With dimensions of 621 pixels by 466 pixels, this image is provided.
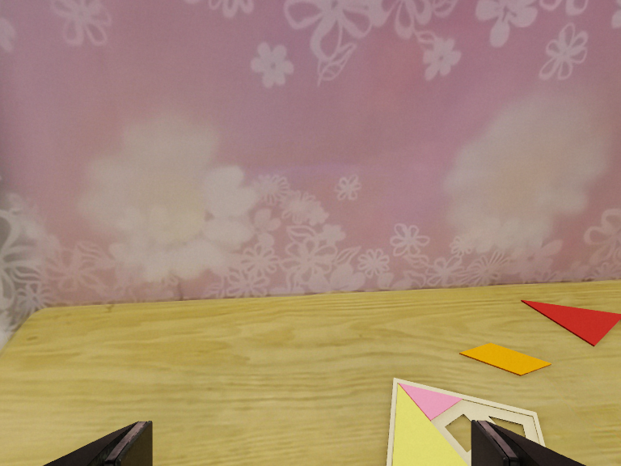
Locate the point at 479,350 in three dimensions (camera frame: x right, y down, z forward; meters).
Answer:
(0.184, 0.128, 0.393)

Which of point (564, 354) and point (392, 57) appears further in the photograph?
point (564, 354)

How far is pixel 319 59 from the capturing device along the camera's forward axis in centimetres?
30.5

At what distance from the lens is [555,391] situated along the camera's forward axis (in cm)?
35.8

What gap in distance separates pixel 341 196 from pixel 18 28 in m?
0.30

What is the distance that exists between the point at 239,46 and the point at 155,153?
0.421 ft

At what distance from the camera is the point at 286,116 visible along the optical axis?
1.087 feet

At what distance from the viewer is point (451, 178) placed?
16.39 inches

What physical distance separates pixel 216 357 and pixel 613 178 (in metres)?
0.49

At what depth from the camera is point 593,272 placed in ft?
1.61

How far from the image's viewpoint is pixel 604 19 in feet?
1.03

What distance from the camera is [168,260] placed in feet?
1.34

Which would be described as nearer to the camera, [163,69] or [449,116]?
[163,69]

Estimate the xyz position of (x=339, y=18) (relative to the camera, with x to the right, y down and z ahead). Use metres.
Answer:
(0.023, -0.172, 0.289)

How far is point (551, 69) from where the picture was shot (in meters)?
0.33

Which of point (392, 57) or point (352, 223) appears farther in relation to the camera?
point (352, 223)

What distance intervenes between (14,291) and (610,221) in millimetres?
688
